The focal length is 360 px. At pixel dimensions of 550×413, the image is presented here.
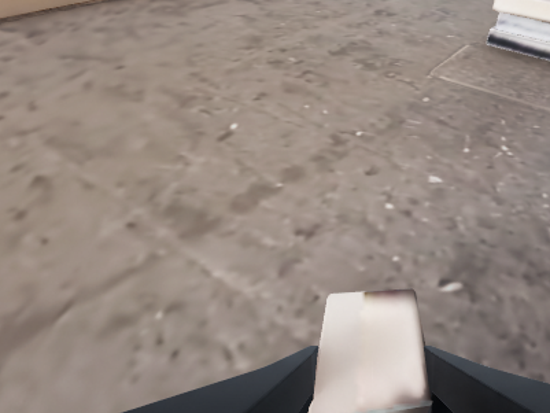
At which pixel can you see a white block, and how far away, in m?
[387,383], 0.087 m

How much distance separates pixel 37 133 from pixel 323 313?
27.1 cm

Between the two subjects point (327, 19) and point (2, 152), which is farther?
point (327, 19)

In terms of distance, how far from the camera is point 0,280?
21.9cm

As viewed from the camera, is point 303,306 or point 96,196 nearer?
point 303,306

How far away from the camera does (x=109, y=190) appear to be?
26.1cm

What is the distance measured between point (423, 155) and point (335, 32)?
23.2cm

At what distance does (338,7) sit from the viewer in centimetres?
46.2

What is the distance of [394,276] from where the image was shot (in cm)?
17.0

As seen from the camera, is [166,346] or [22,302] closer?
[166,346]

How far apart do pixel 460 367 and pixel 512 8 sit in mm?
365

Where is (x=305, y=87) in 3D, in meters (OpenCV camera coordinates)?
(0.031, -0.101, 0.327)

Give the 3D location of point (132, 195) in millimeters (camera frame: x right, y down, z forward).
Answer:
(-83, -5, 253)

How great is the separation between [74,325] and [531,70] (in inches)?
14.90

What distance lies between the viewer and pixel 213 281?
0.625 ft

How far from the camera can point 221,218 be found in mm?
223

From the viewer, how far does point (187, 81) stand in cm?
36.2

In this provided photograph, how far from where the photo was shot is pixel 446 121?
25.8 cm
